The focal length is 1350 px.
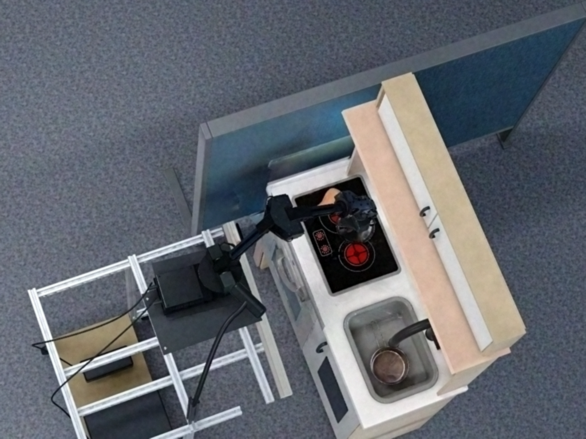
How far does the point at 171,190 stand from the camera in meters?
4.066

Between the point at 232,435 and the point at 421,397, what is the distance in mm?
770

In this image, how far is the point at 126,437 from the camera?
349.4 centimetres

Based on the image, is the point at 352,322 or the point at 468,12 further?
the point at 468,12

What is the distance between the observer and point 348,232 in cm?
341.0

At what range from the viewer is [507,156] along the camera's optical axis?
4.223 metres

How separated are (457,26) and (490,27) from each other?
0.108 meters

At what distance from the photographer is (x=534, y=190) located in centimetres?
419.6

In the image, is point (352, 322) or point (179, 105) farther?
point (179, 105)

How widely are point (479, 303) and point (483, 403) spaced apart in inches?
48.71

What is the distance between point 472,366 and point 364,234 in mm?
618

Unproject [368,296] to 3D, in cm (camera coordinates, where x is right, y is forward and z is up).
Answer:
(18.7, 337.1, -19.3)

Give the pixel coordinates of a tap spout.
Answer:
[399,337]

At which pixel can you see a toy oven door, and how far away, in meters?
[295,311], 3.667 meters

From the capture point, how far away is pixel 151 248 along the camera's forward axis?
4020 mm

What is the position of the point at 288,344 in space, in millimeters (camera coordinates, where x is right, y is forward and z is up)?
(-13, 3970, -368)

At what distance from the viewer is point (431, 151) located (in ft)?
9.505

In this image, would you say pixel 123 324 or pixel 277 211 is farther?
pixel 123 324

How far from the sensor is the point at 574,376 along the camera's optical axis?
13.197 feet

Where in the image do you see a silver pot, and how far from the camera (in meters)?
(385, 364), 3.385 meters
